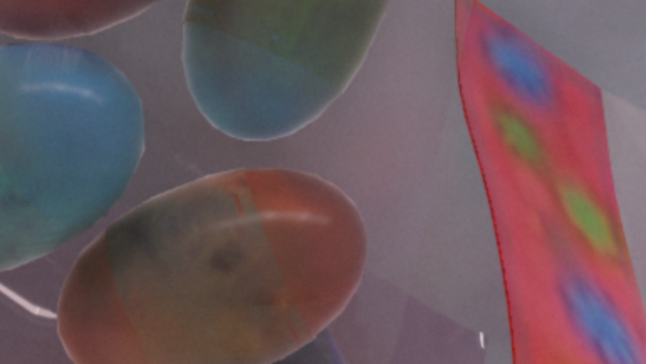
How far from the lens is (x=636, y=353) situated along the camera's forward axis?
0.16 m

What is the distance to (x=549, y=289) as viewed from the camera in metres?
0.15

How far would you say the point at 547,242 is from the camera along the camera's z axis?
0.520 ft

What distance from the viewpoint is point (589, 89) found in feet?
0.62

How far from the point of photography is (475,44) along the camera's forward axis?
179 millimetres

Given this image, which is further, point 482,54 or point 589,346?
point 482,54

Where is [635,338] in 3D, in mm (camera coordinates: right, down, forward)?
(44, 22, 158)

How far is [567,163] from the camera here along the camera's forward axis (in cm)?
17.6

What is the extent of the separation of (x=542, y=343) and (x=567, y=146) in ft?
0.15

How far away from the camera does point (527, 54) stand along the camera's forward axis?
185 millimetres

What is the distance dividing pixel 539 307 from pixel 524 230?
1.3 centimetres

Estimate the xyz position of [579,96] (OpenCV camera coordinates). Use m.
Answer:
(0.043, -0.014, 0.187)

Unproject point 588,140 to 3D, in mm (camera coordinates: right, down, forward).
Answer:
(43, -7, 182)

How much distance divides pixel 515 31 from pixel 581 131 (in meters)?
0.02

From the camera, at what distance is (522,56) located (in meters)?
0.18

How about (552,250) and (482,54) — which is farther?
(482,54)

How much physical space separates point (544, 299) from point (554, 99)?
0.04 metres

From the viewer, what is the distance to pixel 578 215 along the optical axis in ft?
0.55

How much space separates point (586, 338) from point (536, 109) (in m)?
0.04

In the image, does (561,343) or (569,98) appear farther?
(569,98)

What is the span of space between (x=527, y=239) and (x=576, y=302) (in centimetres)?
1.1
